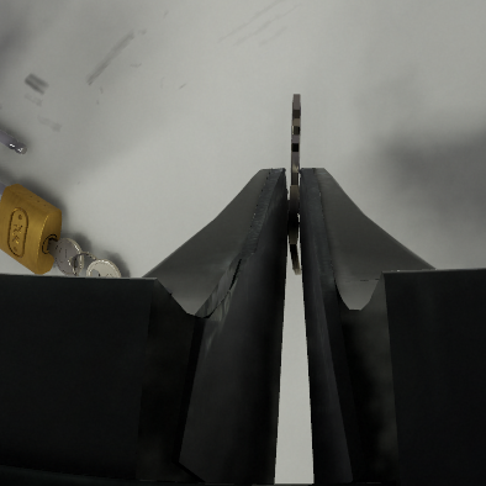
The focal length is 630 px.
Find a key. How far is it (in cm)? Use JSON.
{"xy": [294, 194], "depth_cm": 14.4}
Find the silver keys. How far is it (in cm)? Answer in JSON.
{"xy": [70, 249], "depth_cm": 23.5}
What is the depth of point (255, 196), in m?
0.124
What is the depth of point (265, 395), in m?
0.102
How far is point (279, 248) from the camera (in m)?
0.134
